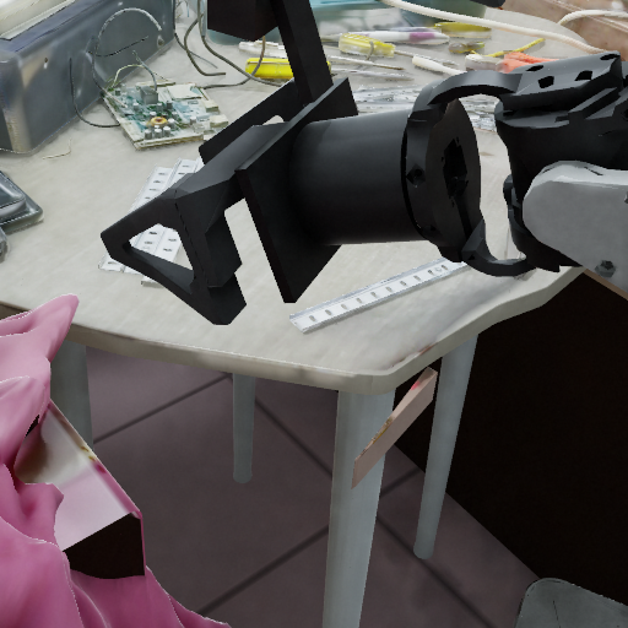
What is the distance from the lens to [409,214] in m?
0.340

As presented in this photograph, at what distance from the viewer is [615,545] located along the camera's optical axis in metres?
1.315

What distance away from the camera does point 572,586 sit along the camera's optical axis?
119.8 cm

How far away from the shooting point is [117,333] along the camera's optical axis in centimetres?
53.6

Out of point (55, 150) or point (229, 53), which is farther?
point (229, 53)

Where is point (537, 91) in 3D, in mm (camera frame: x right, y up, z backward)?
(81, 80, -300)

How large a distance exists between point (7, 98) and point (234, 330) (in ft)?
0.973

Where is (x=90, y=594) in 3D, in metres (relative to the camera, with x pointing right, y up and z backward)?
(-0.073, -0.091, -0.270)

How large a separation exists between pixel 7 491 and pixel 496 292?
16.03 inches

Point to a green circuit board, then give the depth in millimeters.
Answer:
(158, 112), 770 millimeters

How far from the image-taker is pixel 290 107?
0.426 m

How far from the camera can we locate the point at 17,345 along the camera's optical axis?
12.19 inches

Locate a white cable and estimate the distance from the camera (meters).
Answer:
(447, 15), 0.912 meters

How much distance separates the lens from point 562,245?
29.7cm

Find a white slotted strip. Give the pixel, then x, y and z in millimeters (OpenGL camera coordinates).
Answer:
(304, 324), at (-6, -7, -550)

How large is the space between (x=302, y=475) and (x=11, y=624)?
1442mm

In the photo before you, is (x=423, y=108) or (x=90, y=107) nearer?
(x=423, y=108)

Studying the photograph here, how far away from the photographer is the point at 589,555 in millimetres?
1371

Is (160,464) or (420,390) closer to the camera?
(420,390)

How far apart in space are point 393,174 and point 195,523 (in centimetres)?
132.1
